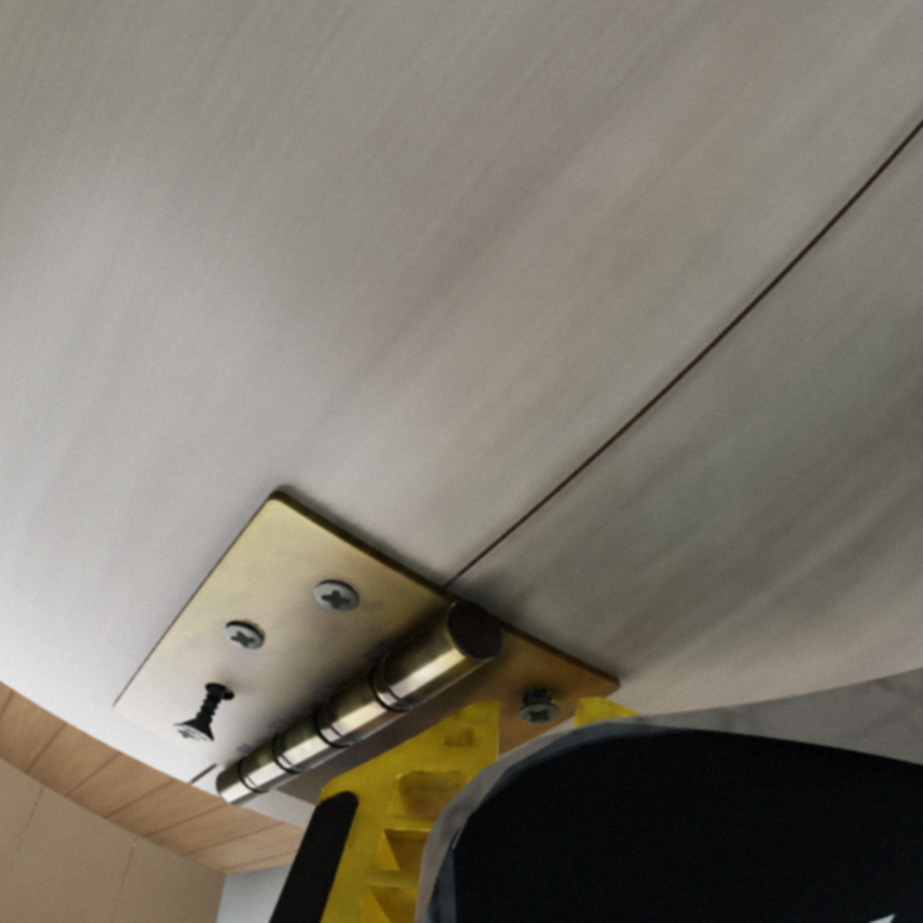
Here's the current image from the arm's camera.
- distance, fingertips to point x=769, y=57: 0.11 m
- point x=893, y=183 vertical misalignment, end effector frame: 0.10 m up
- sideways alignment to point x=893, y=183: 0.04 m right
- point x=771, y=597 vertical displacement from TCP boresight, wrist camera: 0.02 m up
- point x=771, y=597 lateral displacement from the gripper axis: 0.04 m right
